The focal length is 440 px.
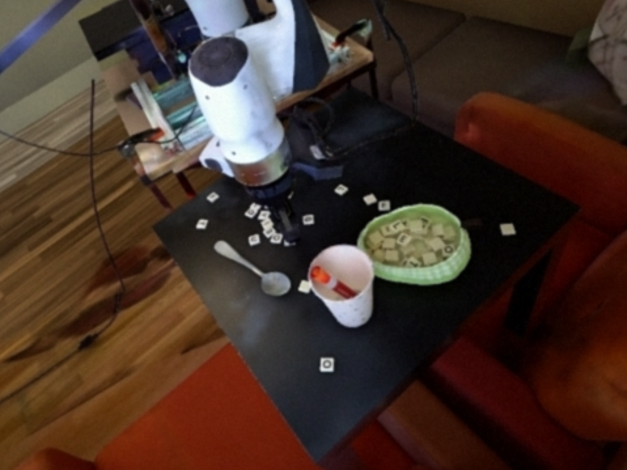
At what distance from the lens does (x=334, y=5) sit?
2227 mm

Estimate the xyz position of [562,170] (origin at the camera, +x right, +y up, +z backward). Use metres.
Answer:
(0.648, 0.170, -1.150)

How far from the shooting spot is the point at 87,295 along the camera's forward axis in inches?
78.72

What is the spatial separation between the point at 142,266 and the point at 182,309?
1.166 ft

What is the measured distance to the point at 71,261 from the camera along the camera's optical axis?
2.151 metres

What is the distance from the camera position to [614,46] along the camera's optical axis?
1389 mm

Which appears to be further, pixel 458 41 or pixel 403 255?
pixel 458 41

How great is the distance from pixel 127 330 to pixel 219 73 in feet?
5.367

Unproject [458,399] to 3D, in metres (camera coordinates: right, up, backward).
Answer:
(0.284, -0.322, -0.891)

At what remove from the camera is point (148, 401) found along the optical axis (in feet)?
5.367

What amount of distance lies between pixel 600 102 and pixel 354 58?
0.911 metres

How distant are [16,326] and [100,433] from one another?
2.471 ft

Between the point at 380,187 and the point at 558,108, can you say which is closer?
the point at 380,187

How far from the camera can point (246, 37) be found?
1.767 feet

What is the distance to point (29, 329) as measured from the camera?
1955 millimetres

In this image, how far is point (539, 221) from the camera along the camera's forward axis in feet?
2.287
